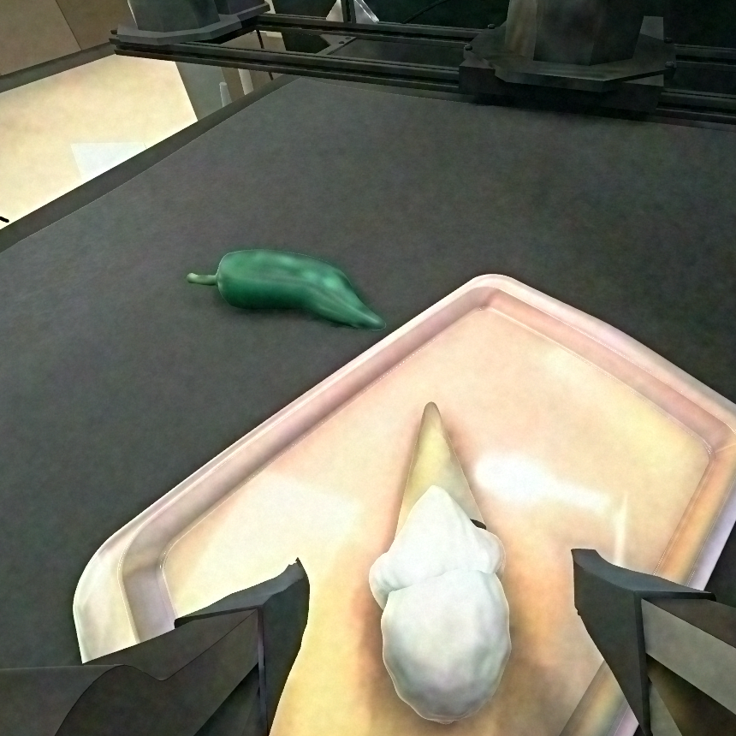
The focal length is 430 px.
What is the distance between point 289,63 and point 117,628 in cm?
56.3

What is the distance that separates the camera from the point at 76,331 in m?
0.253

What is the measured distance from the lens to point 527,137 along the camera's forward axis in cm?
34.7

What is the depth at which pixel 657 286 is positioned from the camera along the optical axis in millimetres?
220

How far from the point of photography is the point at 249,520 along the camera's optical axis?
6.85 inches

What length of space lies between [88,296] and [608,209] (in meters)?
0.332

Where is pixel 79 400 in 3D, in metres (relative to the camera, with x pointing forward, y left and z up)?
(0.222, 0.127, -0.012)

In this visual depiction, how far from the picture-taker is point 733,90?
1.242ft

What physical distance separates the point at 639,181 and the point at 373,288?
0.750 ft

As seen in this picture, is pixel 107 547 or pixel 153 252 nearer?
pixel 107 547

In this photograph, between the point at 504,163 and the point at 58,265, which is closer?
the point at 58,265

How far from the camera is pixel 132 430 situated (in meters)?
0.208

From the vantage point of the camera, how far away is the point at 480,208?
286mm

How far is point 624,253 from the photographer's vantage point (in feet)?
0.786

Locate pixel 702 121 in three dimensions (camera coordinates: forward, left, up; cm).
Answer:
(33.9, -31.7, 23.4)

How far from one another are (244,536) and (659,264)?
25.7cm

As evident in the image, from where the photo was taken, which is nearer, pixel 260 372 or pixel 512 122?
pixel 260 372

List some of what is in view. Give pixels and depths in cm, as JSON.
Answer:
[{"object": "green chili", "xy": [329, 286], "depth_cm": 22.7}]
